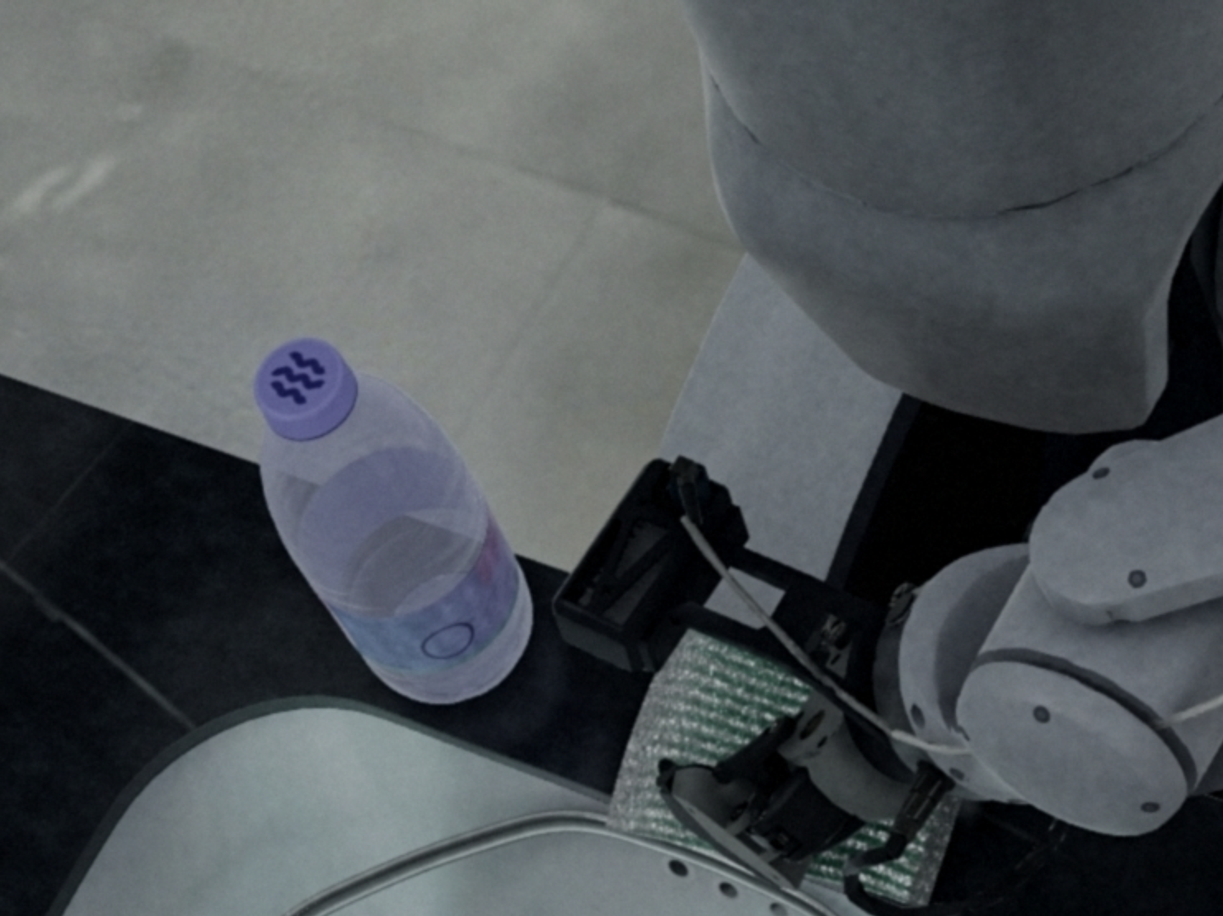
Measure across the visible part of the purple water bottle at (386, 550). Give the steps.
Real span: about 7.1 cm
Opposite edges: (318, 596), (481, 487)
Span in the image = sqrt((481 - 318)^2 + (596 - 487)^2) = 196 px
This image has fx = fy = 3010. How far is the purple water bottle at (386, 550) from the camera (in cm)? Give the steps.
Distance = focal length * real span / span in the image = 3010 * 7.1 / 196 = 109.0 cm
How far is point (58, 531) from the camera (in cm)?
125.0
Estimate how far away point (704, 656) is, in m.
1.141
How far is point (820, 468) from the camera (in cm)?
165.9
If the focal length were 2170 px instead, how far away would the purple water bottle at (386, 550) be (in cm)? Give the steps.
Distance = focal length * real span / span in the image = 2170 * 7.1 / 196 = 78.6 cm
